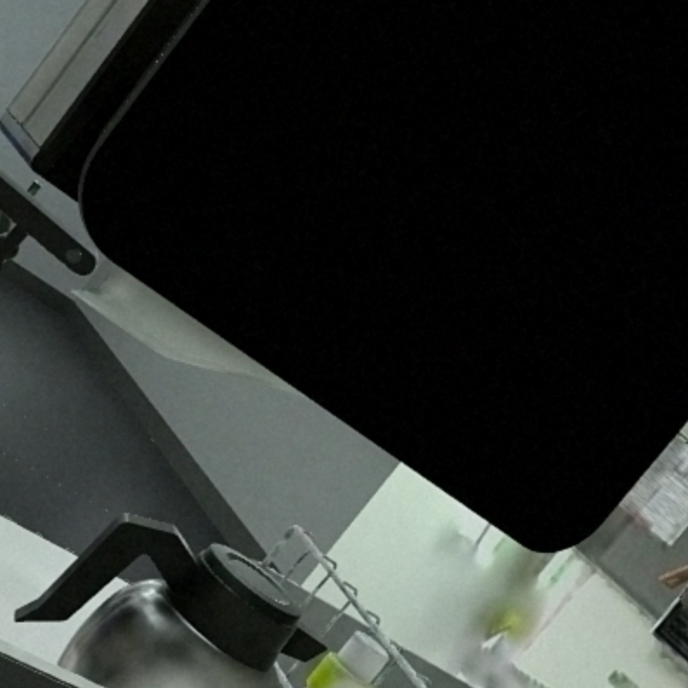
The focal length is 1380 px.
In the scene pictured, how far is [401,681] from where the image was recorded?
143.1 cm

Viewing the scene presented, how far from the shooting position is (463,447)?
28.79 inches

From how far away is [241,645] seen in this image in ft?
3.26

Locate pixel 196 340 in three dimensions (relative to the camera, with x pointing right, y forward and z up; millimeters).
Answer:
(-85, 787, 2)

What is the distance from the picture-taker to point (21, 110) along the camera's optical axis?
0.70 meters

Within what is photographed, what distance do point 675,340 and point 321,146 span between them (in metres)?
0.25

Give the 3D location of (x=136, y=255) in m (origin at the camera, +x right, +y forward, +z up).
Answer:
(-0.092, 0.604, 0.039)

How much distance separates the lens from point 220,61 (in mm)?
587

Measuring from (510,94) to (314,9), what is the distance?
0.368ft

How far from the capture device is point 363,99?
625 mm

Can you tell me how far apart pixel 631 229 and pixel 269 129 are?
21.5cm

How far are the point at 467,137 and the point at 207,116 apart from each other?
132 millimetres

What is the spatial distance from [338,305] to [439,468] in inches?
4.72

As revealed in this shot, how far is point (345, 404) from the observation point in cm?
68.7

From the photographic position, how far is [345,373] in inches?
26.74

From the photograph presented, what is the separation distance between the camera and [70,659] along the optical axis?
100.1cm

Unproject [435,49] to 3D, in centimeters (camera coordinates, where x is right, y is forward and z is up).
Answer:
(4.1, 63.1, 13.3)
